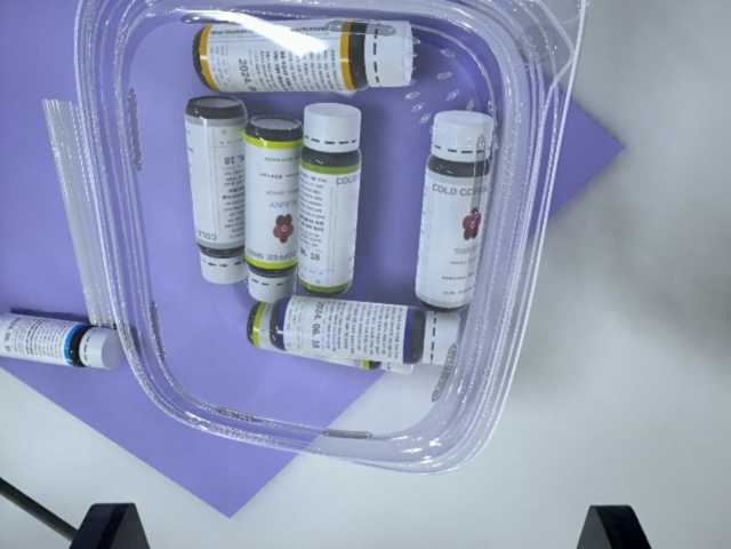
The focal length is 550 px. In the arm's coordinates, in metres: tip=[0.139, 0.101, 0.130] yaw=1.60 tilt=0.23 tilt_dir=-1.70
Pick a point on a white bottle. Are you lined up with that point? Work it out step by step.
White bottle: at (37, 344)
Where the gripper would land: (416, 292)
Error right in the image ≈ -0.207 m
Error up in the image ≈ -0.082 m
Image right, in the arm's axes = (cos(yaw), sin(yaw)) = (cos(1.60), sin(1.60)) = (-0.029, 1.000)
Image up, in the arm's axes = (-sin(yaw), cos(yaw)) = (-1.000, -0.029)
Move = error right · image right + error up · image up = -0.207 · (-0.029, 1.000) + (-0.082) · (-1.000, -0.029) = (0.088, -0.205) m
Target = tip + move = (0.139, 0.101) + (0.088, -0.205) = (0.227, -0.104) m
Distance to move = √(0.088² + (-0.205)²) = 0.223 m
Lined up (within 0.02 m)? 0.223 ≥ 0.02, so no
